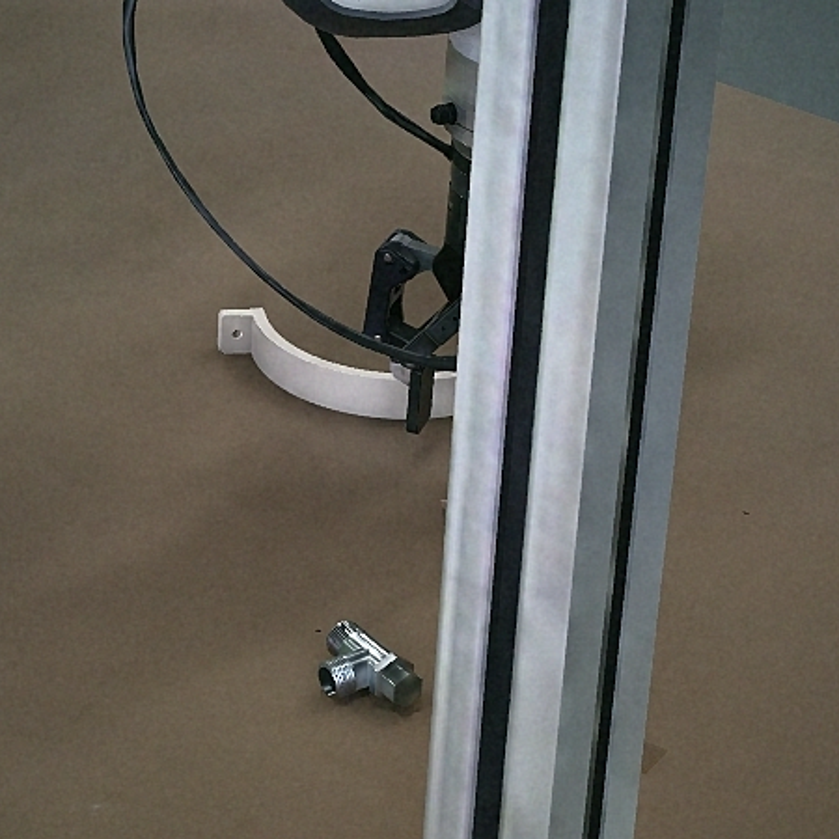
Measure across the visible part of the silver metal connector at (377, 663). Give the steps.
Real size: about 3.9 cm
Edge pixels: (330, 658), (413, 667)
Size in pixels = sqrt((413 - 330)^2 + (667 - 658)^2) = 83 px
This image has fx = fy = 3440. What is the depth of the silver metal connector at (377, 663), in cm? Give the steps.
Distance from the camera = focal length * real size / size in pixels = 3440 * 3.9 / 83 = 161.6 cm
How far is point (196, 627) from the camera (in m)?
1.659
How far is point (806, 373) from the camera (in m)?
1.917
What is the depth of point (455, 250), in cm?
170.5
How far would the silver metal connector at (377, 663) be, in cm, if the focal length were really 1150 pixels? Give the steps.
Distance from the camera = focal length * real size / size in pixels = 1150 * 3.9 / 83 = 54.0 cm
